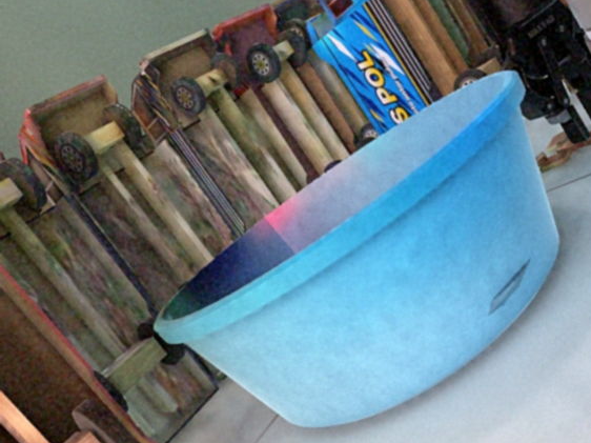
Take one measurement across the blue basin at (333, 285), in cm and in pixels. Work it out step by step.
True size ≈ 23.8 cm
Opposite edges: (236, 381), (538, 166)
Size in the image = √((538 - 236)² + (381 - 166)²) = 371 px
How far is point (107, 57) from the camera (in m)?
2.077
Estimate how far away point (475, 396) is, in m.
0.325
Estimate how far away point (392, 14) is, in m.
0.782
